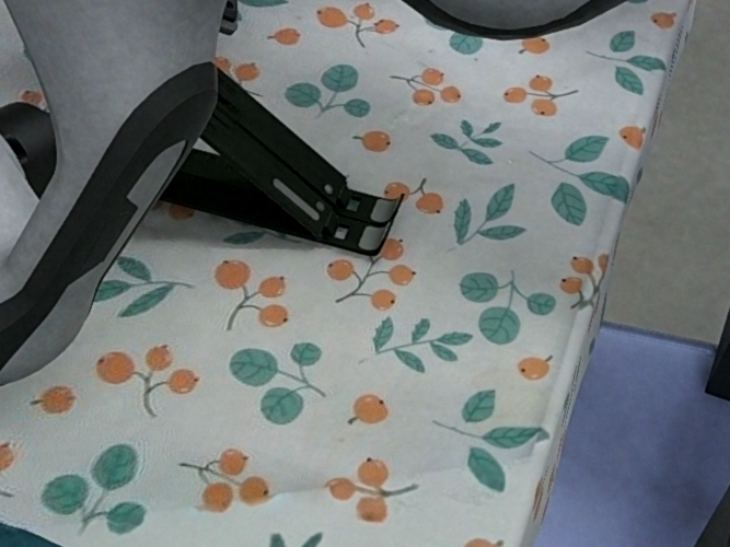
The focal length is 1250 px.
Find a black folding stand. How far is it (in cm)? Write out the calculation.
Position in the image: (286, 173)
Opposite edges: (201, 139), (392, 224)
Apparent size = sqrt((392 - 201)**2 + (224 - 139)**2) = 209 px
Real size ~ 16.5 cm
Depth = focal length * real size / apparent size = 1250 * 16.5 / 209 = 98.7 cm
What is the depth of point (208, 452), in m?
0.859
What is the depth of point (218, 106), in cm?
93.8
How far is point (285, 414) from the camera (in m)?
0.879
